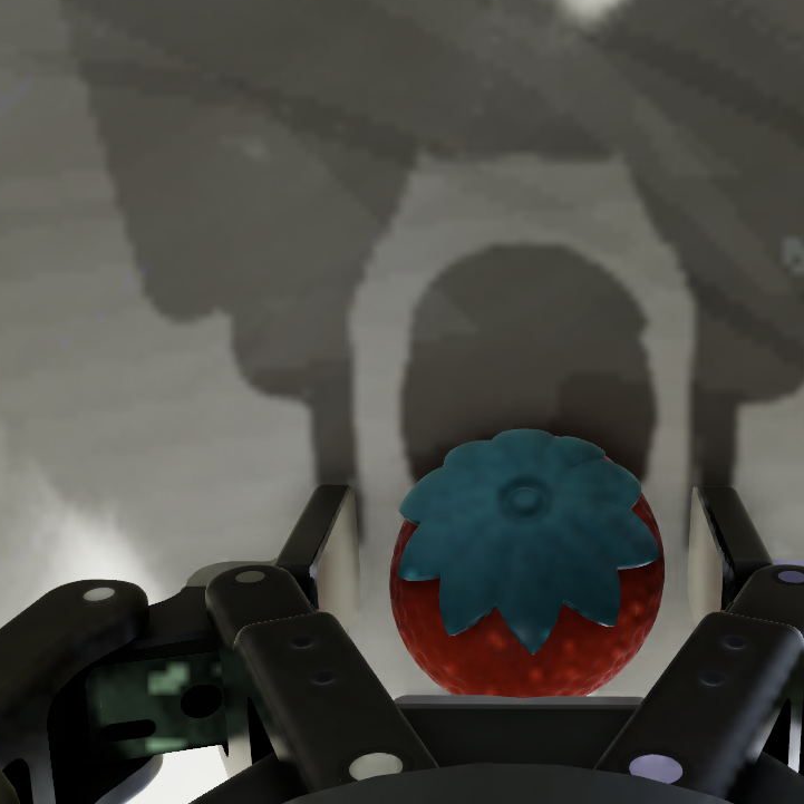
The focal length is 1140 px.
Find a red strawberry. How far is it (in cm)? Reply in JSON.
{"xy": [499, 530], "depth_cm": 16.7}
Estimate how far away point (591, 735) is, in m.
0.122
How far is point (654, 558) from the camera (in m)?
0.173
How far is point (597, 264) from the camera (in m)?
0.194
